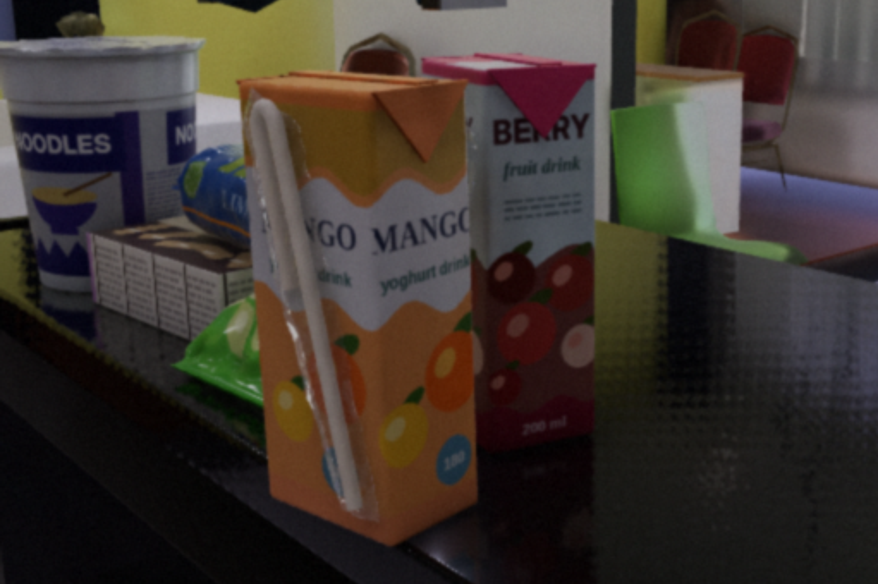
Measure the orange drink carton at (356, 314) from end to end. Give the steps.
Physical span: about 12.0 cm
Edge pixels: (352, 72), (361, 534)
Apparent span = sqrt((361 - 352)^2 + (534 - 72)^2) = 462 px
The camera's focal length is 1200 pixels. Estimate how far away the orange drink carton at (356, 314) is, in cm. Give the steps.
Distance from the camera = focal length * physical span / apparent span = 1200 * 12.0 / 462 = 31.2 cm
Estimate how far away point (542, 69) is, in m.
0.35
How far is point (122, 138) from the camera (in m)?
0.54
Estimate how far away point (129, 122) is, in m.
0.54
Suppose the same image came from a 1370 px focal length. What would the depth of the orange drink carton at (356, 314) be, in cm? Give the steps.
Distance from the camera = focal length * physical span / apparent span = 1370 * 12.0 / 462 = 35.6 cm
